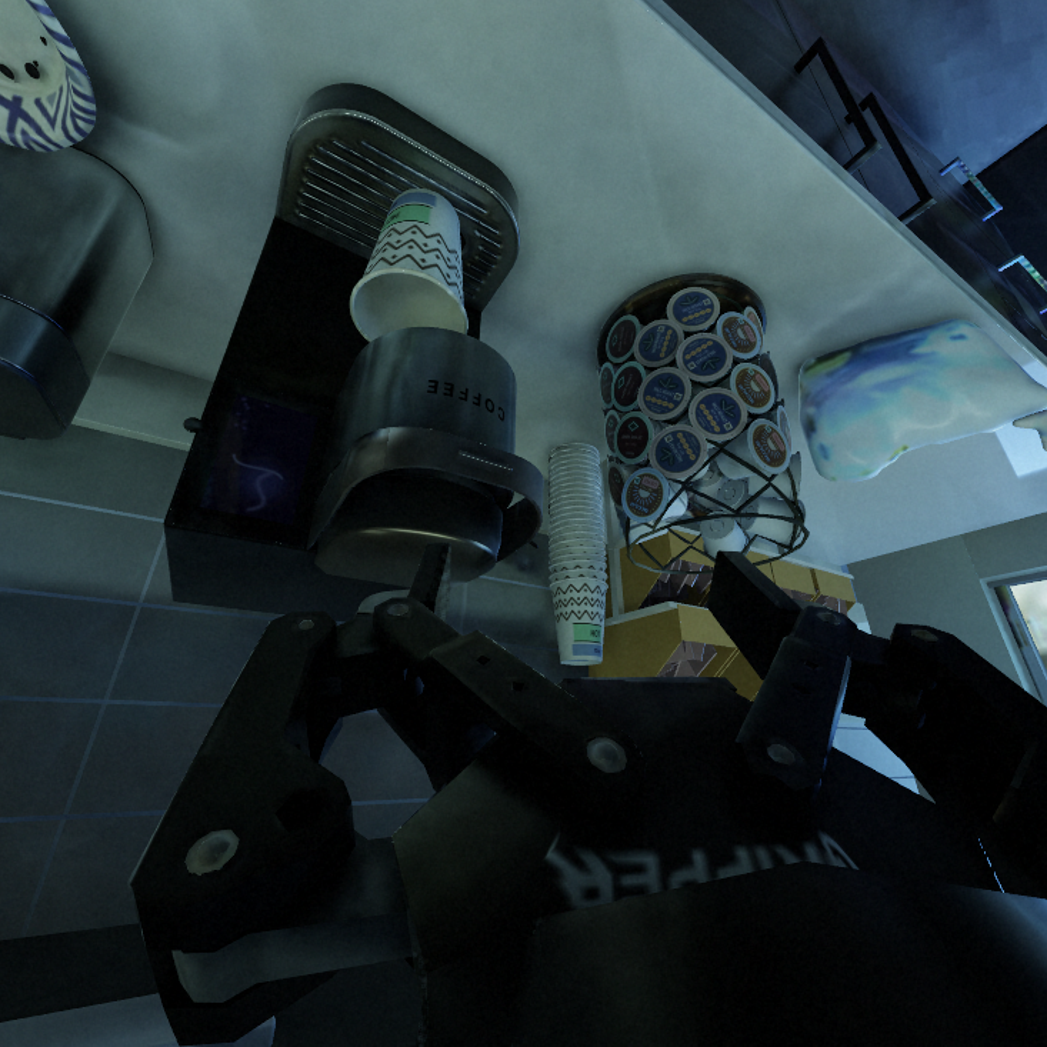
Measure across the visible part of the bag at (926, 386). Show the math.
Real span ≈ 13.6 cm
Edge pixels: (917, 328), (936, 444)
Apparent span = √((936 − 917)² + (444 − 328)²) = 118 px
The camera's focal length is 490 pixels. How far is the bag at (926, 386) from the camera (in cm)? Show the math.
Distance = focal length × real span ÷ apparent span = 490 × 13.6 ÷ 118 = 56.5 cm
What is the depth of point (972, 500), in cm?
98.6
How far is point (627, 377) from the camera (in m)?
0.500
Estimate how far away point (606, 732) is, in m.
0.073
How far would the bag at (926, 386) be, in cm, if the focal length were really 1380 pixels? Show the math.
Distance = focal length × real span ÷ apparent span = 1380 × 13.6 ÷ 118 = 159.1 cm
